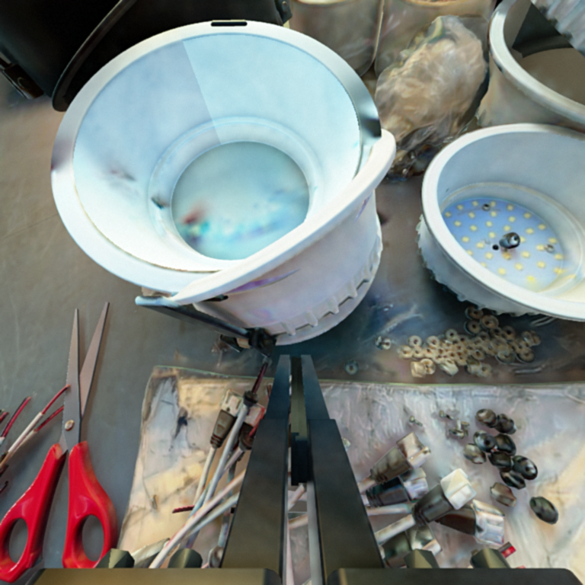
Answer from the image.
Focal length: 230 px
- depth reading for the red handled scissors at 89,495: 5.9 inches
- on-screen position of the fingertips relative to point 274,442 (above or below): above
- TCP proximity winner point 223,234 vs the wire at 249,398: the wire at 249,398
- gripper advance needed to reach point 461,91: 3.4 inches
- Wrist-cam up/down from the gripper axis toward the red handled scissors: down
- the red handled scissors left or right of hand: left
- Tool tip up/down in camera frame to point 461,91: up
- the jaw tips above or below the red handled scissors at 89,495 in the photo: above
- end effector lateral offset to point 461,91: right 4.5 inches
